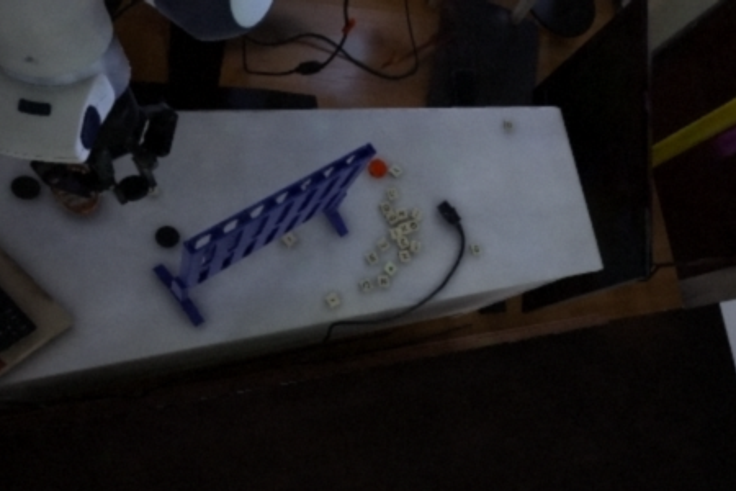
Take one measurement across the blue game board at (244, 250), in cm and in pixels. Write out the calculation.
Real size ≈ 28.3 cm
Opposite edges: (171, 295), (349, 186)
Size in the image = √((349 − 171)² + (295 − 186)²) = 209 px
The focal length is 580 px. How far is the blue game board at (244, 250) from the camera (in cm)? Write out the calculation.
Depth = focal length × real size ÷ size in the image = 580 × 28.3 ÷ 209 = 78.5 cm
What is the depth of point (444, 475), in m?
1.60
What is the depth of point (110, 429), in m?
1.28
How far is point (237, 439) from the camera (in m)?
1.39
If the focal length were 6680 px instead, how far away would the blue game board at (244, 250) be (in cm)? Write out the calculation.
Depth = focal length × real size ÷ size in the image = 6680 × 28.3 ÷ 209 = 904.5 cm
